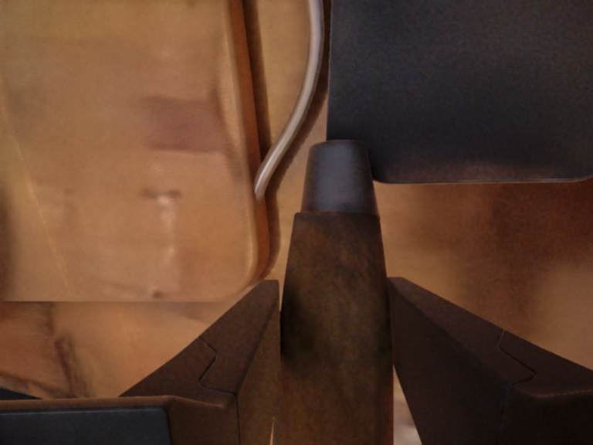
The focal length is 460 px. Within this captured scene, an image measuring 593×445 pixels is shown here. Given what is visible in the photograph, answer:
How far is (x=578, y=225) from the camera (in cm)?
16.2

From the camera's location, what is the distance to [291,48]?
0.593 feet

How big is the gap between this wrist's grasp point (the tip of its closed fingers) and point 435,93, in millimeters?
59

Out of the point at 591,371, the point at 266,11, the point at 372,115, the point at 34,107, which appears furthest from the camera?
the point at 34,107

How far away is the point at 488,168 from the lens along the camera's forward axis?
110 millimetres

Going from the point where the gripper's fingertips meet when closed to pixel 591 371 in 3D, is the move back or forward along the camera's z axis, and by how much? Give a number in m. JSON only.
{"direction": "back", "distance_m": 0.049}

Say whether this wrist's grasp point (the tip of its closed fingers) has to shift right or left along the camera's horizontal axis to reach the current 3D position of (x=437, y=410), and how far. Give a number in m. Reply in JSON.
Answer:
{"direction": "right", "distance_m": 0.018}

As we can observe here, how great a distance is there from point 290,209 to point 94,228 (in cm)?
9.0

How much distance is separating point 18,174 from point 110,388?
119mm

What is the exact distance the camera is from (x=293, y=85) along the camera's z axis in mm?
183

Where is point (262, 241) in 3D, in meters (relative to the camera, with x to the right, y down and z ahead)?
(-0.014, 0.008, 0.191)

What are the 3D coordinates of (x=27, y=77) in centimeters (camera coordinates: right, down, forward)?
(-11.9, -6.4, 20.1)

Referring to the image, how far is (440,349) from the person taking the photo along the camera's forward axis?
0.077 metres

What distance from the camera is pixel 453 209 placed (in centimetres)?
17.3

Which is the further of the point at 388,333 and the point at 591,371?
the point at 388,333

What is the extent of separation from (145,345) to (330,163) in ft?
0.556

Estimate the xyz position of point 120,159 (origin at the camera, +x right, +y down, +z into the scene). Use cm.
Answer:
(-7.5, -2.7, 19.5)

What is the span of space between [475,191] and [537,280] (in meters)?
0.040

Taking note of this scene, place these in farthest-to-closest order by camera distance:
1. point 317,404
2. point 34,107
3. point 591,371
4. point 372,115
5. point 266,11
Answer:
point 34,107, point 266,11, point 372,115, point 317,404, point 591,371

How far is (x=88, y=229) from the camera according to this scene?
0.681 ft

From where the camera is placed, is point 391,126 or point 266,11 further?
point 266,11

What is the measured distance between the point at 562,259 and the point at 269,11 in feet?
0.476

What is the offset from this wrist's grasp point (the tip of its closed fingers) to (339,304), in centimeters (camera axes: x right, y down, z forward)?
(0.3, -0.1, -1.3)

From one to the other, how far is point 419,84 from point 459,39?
15 millimetres

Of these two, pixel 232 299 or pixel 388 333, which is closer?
pixel 388 333

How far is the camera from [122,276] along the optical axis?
20.7 centimetres

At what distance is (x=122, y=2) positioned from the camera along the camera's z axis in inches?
7.11
